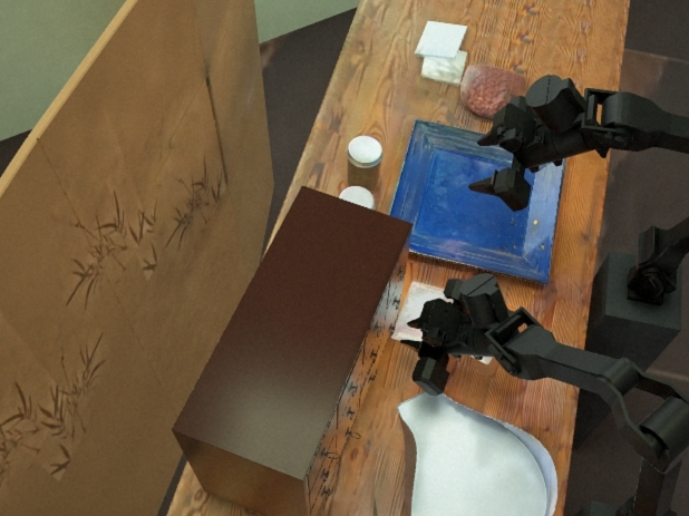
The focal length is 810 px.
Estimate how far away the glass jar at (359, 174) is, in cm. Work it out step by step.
Real size ~ 6.3 cm
Opposite edges: (346, 174), (379, 176)
Size in the image = sqrt((379 - 346)**2 + (176 - 174)**2) = 33 px
Depth = focal length * real size / size in the image = 810 * 6.3 / 33 = 154.6 cm
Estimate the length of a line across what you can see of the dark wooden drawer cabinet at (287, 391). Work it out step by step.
Real size ~ 47.4 cm
Opposite edges: (229, 501), (383, 213)
Size in the image = sqrt((383 - 229)**2 + (501 - 213)**2) = 327 px
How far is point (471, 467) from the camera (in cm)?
129.7
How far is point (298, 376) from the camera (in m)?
1.036
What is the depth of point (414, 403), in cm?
134.3
